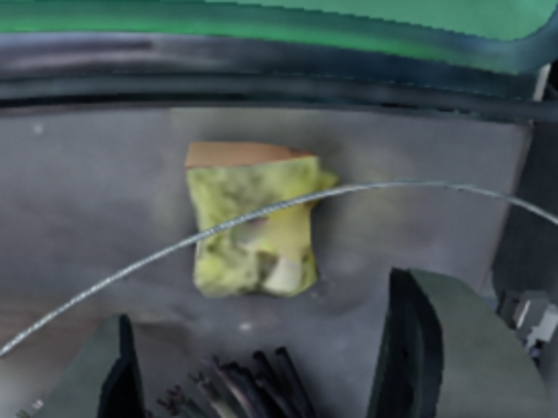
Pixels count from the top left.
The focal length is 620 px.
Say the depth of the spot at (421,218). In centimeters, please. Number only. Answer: 16.9
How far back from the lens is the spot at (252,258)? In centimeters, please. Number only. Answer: 15.9
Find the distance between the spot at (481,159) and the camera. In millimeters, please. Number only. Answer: 159
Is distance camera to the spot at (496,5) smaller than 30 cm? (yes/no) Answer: Yes
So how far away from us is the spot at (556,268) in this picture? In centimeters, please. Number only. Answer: 30.1
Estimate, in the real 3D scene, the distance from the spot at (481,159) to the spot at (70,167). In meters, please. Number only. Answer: 0.108
